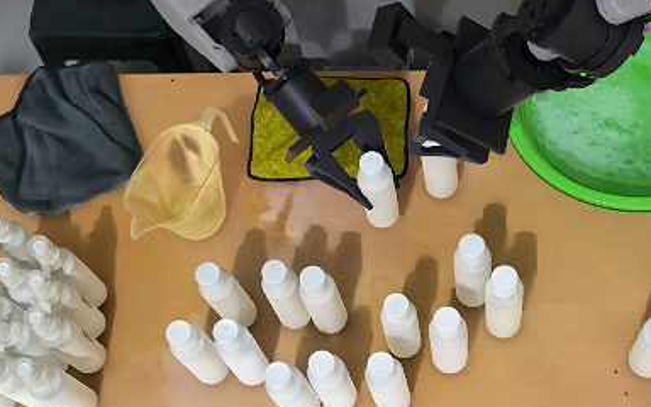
[request] I need the depth offset of the yellow plastic measuring jug at pixel (185, 190) relative to the white plastic bottle at pixel (400, 338), please.
[reply] 7.7 inches
[request] I need the depth offset of the spot at (360, 58) relative to the spot at (75, 262), please.
[reply] 14.2 inches
[request] Tell me the distance from the camera to the dark grey cloth at pixel (60, 111).
[reply] 45.3 inches
